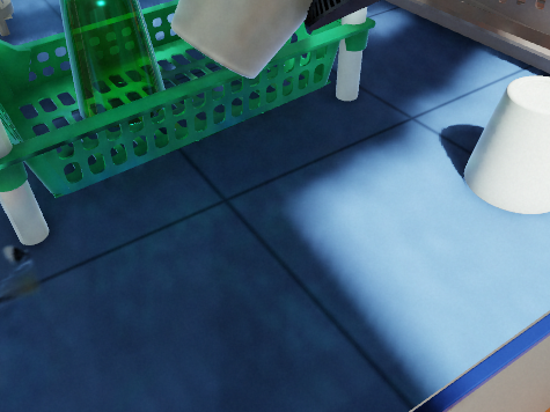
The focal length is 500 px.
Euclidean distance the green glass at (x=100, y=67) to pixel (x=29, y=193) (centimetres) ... 12.2
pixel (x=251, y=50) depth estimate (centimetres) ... 23.6
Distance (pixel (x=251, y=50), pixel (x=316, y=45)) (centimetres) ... 19.8
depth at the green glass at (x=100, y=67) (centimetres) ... 39.8
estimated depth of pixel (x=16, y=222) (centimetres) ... 34.8
